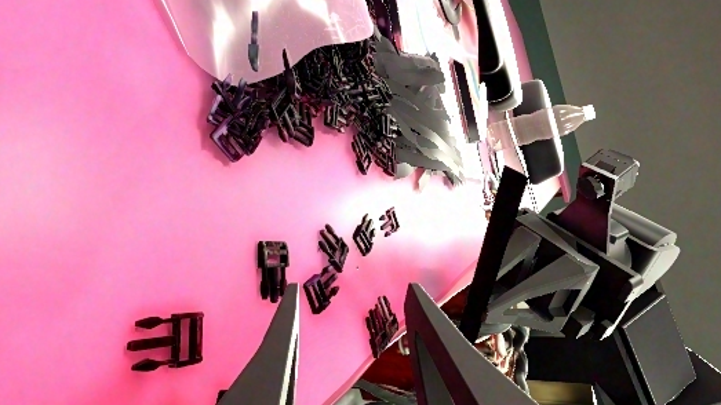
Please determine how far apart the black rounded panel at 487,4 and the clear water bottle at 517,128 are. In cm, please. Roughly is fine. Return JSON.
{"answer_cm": 28}
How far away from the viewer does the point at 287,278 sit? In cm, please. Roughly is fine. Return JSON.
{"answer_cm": 24}
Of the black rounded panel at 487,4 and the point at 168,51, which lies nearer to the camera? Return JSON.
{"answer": "point at 168,51"}
